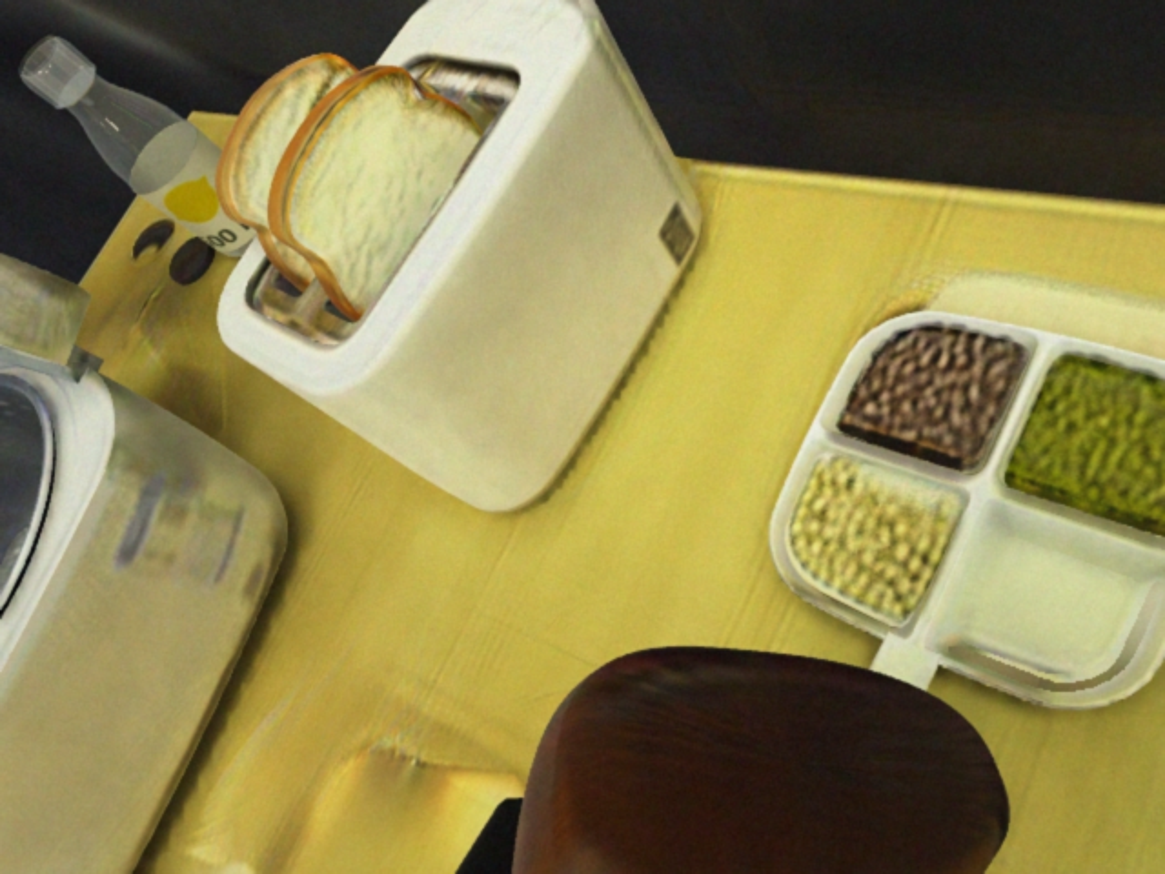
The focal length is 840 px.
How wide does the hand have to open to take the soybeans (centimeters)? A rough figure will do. 7 cm
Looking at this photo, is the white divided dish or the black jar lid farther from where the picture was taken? the black jar lid
